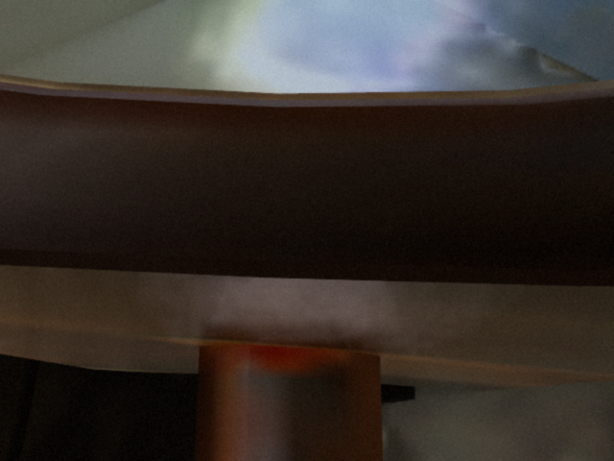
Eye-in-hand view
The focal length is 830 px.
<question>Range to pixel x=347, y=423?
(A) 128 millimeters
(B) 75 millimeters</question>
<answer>(B) 75 millimeters</answer>
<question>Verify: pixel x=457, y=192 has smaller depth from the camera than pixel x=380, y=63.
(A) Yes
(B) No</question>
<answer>(A) Yes</answer>
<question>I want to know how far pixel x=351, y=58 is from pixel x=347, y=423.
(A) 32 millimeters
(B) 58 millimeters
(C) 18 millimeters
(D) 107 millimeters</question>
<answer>(A) 32 millimeters</answer>
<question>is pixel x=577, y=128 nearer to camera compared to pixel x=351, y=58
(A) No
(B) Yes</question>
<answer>(B) Yes</answer>
